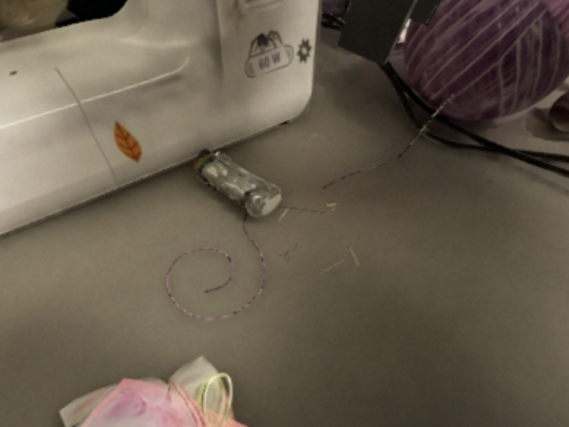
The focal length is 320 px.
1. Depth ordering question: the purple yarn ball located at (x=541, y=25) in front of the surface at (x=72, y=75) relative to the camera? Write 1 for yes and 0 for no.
0
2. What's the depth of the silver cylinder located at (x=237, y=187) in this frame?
25.6 cm
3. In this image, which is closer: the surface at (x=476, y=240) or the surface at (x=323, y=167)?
The surface at (x=476, y=240)
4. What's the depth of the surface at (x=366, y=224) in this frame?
26.9 cm
